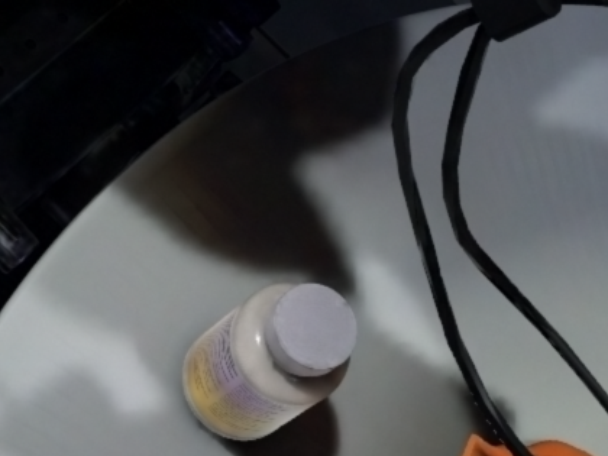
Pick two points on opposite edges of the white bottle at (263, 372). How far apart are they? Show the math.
True size ≈ 5.4 cm
Edge pixels: (224, 317), (294, 416)
Size in pixels = √((294 - 224)² + (416 - 317)²) = 121 px
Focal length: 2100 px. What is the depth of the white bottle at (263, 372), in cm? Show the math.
Depth = focal length · true size / size in pixels = 2100 · 5.4 / 121 = 93.7 cm
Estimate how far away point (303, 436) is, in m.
1.003
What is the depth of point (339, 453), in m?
1.009
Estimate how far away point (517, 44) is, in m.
1.127
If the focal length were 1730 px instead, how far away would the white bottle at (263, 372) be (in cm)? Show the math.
Depth = focal length · true size / size in pixels = 1730 · 5.4 / 121 = 77.2 cm
